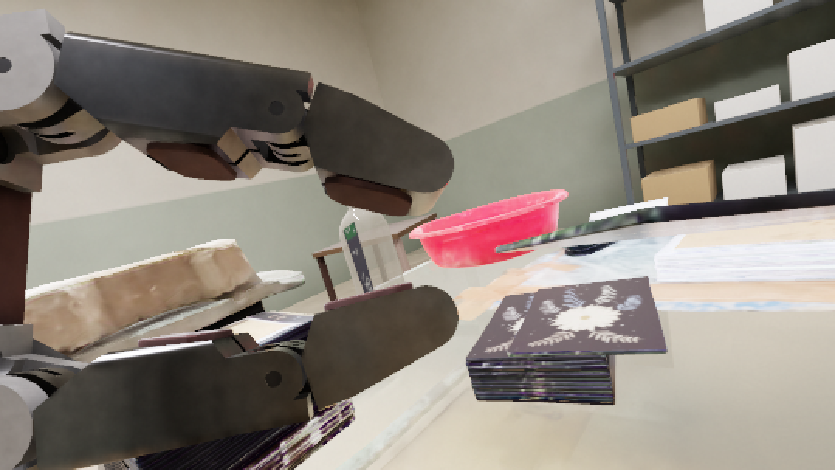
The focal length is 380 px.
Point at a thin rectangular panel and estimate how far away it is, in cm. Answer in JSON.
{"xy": [696, 213], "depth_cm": 8.7}
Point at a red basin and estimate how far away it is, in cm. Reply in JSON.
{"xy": [513, 216], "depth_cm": 80.5}
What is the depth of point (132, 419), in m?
0.110
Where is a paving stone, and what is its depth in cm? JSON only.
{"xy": [130, 297], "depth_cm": 35.8}
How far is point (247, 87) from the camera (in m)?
0.122
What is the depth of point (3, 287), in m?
0.136
